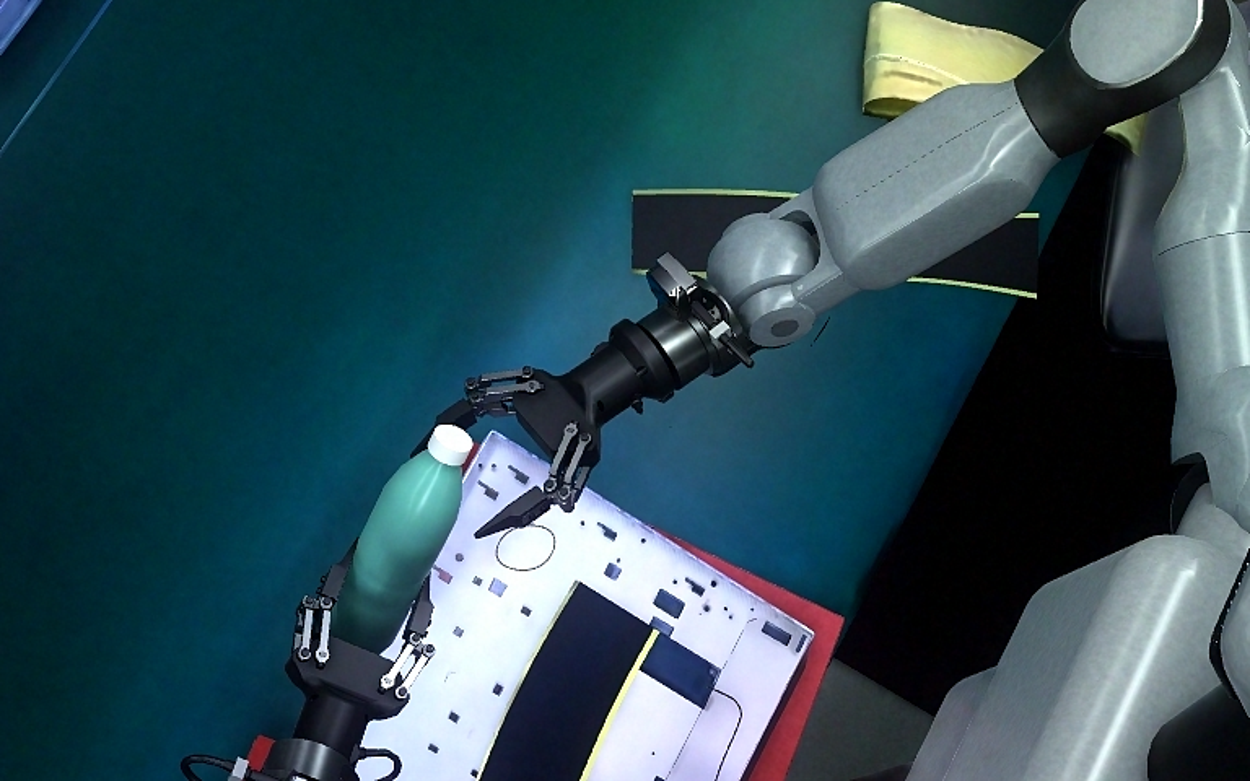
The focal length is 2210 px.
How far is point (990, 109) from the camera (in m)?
1.62
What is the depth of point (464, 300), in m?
2.01
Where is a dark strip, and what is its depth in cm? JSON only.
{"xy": [567, 676], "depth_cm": 186.6}
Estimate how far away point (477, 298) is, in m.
2.02
